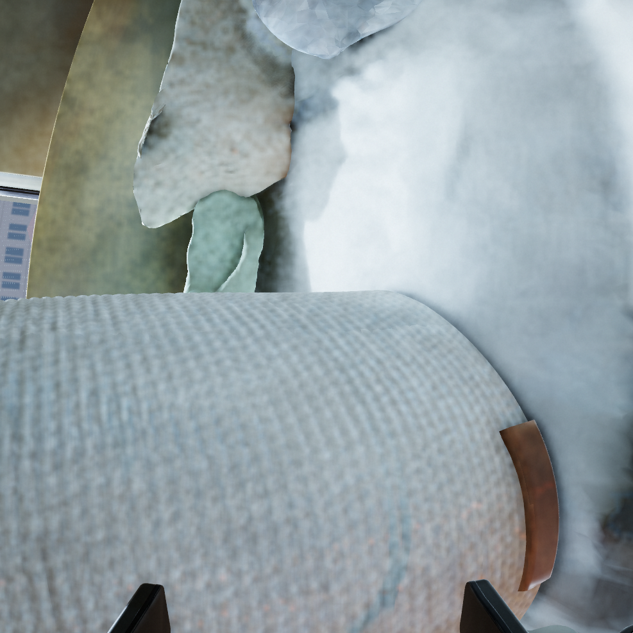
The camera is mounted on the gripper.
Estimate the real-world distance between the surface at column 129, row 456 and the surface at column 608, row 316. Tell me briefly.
About 28.4 cm apart.
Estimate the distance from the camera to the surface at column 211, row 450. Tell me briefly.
17.2 cm from the camera.
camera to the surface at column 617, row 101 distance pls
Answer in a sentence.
It's 22.2 cm away.
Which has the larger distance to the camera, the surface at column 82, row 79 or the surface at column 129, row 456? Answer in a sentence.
That would be the surface at column 82, row 79.
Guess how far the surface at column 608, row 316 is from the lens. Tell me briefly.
Approximately 23.6 cm.
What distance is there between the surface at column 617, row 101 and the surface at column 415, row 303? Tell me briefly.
Approximately 22.8 cm.
